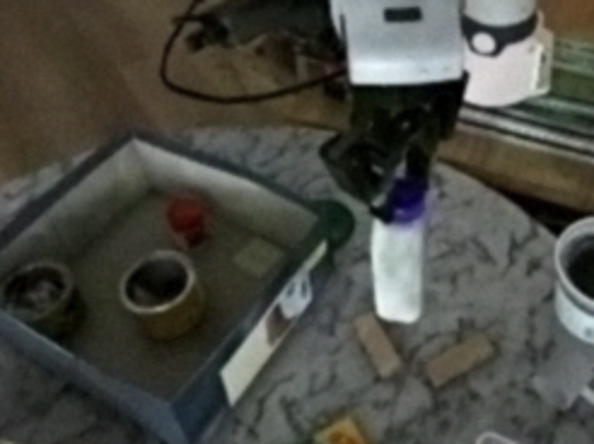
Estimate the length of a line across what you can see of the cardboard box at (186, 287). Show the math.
Actual size: about 33.7 cm
Edges: (40, 195), (279, 345)
Apparent size = sqrt((279 - 40)^2 + (345 - 195)^2) = 282 px
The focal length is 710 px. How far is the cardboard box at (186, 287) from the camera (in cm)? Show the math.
Distance = focal length * actual size / apparent size = 710 * 33.7 / 282 = 84.8 cm
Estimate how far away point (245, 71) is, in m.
2.39
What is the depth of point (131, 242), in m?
0.92
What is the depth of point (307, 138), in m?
1.06
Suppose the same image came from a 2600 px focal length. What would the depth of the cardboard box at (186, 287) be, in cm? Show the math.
Distance = focal length * actual size / apparent size = 2600 * 33.7 / 282 = 310.7 cm
